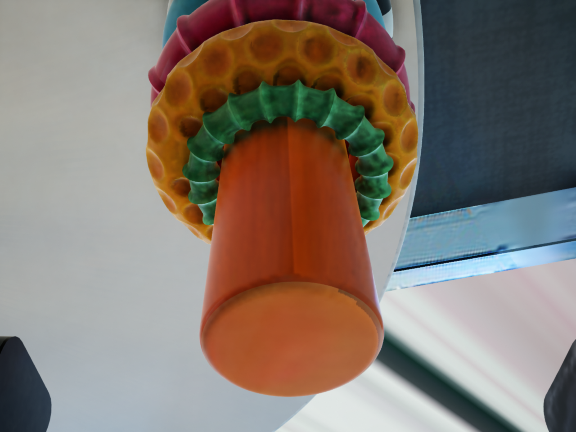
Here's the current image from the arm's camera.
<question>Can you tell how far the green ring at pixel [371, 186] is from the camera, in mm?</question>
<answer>Estimated at 162 millimetres.</answer>
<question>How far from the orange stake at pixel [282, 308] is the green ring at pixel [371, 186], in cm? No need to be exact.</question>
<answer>That's roughly 7 centimetres.</answer>
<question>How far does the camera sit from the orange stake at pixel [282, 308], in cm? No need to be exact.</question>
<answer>Roughly 11 centimetres from the viewpoint.</answer>
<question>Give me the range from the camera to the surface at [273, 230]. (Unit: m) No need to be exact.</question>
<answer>Depth: 0.11 metres.</answer>
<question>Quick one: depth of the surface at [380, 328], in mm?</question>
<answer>I'd say 112 millimetres.</answer>
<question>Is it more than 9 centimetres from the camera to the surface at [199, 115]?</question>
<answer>yes</answer>
